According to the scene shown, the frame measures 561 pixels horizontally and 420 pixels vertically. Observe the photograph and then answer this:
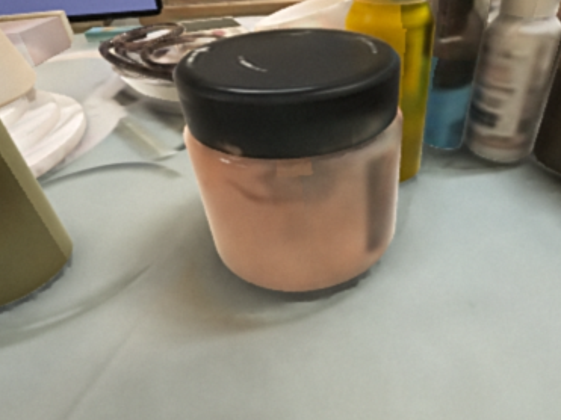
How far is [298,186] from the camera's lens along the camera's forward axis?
9.7cm

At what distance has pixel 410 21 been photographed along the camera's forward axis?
0.389 feet

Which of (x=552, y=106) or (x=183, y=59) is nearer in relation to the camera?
(x=183, y=59)

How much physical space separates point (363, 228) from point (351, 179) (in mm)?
21

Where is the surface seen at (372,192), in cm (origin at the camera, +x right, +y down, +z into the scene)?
(2.9, -0.5, 10.6)

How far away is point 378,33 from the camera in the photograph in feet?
0.401

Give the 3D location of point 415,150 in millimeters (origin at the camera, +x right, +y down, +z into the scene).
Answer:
(62, -27, 155)

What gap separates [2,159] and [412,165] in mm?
145

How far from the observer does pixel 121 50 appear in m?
0.280

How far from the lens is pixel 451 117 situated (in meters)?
0.168

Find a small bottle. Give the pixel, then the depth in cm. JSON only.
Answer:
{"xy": [520, 68], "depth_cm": 13.6}

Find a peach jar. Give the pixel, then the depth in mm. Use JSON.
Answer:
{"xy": [289, 250], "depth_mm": 113}

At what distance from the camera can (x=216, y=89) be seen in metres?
0.090

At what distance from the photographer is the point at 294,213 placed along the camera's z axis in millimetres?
103

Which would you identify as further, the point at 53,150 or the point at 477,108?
the point at 53,150

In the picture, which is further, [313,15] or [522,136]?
[313,15]

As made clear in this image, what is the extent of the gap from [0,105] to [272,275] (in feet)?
0.608

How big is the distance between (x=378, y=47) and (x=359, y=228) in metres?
0.057

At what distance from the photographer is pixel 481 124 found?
0.163 m
